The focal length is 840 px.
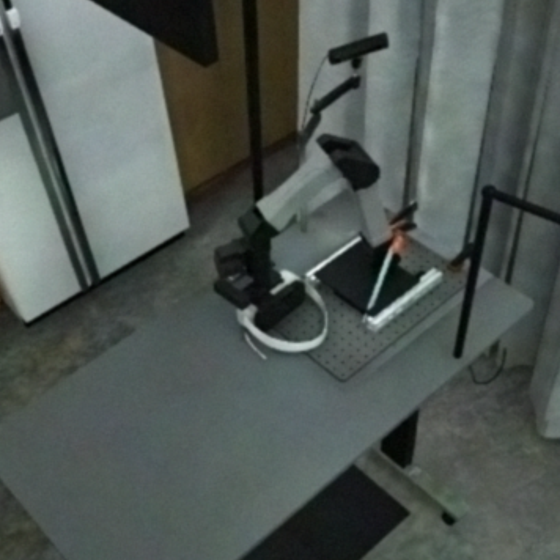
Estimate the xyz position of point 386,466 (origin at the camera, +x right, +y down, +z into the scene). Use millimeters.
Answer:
(366, 643, 2869)

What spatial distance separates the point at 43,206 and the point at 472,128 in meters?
1.525

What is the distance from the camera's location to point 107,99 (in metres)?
3.019

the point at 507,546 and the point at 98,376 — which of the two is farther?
the point at 507,546

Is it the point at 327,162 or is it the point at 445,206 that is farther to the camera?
the point at 445,206

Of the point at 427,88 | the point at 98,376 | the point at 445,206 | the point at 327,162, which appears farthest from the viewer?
the point at 445,206

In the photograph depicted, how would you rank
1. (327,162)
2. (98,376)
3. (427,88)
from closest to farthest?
(327,162) < (98,376) < (427,88)

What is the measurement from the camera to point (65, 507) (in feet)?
5.574

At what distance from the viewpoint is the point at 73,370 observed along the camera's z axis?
324.4 cm

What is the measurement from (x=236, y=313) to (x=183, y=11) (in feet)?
3.036

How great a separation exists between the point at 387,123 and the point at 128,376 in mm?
1232

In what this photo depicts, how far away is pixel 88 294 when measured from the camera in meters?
3.528

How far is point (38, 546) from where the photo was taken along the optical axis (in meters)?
2.716

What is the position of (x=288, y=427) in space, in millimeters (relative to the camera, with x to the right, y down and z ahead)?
(19, 322, 1819)

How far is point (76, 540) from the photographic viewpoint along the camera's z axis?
5.396 ft

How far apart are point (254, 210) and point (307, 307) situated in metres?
0.345

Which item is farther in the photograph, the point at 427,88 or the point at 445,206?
the point at 445,206

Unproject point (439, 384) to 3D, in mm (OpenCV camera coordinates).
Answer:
(356, 235, 1883)

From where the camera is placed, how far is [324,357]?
193.4cm

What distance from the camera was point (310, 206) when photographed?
10.630 feet

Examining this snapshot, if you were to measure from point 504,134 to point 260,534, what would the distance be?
4.868ft

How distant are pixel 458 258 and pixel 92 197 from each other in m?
1.614

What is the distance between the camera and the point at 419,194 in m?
2.676
